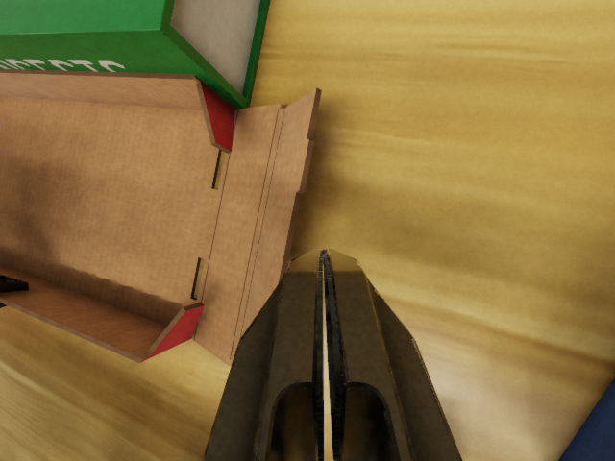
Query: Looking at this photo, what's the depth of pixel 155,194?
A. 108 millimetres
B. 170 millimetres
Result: B. 170 millimetres
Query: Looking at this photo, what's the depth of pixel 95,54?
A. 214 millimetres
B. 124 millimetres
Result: B. 124 millimetres
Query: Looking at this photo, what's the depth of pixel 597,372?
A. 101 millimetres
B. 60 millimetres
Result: A. 101 millimetres
